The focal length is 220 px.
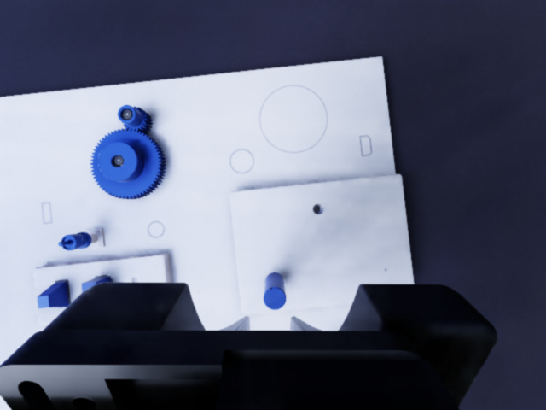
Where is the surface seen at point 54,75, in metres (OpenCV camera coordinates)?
(-0.210, -0.124, 0.214)

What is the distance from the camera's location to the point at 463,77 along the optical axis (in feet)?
0.700

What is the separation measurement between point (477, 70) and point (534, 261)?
0.190 m

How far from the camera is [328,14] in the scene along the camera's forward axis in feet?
0.704

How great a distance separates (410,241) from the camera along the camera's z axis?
0.211m

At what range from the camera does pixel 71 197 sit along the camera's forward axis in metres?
0.206

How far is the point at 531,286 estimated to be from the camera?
0.210 m

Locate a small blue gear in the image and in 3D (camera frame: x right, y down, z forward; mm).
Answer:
(139, 116), at (-115, -76, 191)

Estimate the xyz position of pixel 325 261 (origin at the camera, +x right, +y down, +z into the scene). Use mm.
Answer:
(45, 49, 191)

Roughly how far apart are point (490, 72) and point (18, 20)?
458 mm

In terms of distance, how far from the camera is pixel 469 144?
0.212 m

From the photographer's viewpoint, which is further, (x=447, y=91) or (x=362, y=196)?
(x=447, y=91)

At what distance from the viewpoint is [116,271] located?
196mm

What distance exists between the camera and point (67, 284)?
0.196 meters

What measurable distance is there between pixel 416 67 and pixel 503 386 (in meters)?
0.312

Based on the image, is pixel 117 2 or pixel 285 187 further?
pixel 117 2

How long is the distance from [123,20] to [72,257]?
0.230 metres

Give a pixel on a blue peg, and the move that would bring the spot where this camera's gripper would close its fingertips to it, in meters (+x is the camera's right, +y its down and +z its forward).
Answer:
(274, 293), offset (0.003, -0.014, 0.012)
